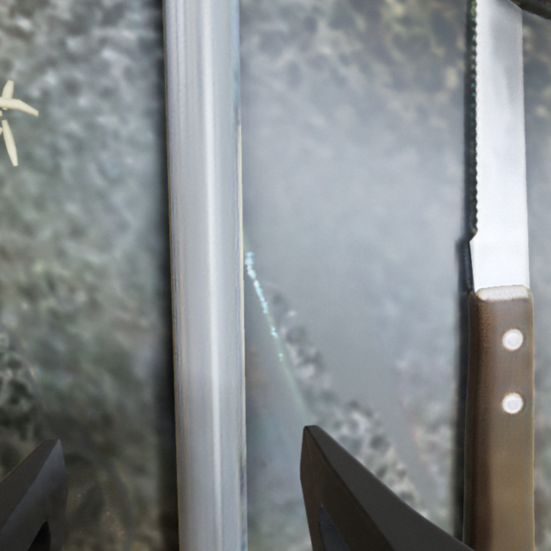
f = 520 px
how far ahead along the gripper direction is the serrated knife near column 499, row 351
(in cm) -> About 6.3 cm.
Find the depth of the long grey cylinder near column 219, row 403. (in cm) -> About 16.3 cm.
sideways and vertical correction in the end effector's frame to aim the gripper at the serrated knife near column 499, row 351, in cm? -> 10.8 cm to the right / 2.3 cm down.
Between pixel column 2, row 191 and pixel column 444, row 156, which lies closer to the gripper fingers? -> Pixel column 2, row 191.
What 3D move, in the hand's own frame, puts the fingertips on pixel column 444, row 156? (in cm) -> 9.3 cm to the right / 3.6 cm up / 9.8 cm forward.
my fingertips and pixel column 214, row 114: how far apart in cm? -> About 9.6 cm.
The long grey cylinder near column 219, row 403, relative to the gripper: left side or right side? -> Right.
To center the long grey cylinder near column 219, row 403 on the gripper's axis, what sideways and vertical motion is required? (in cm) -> 1.1 cm to the right / 2.8 cm down.
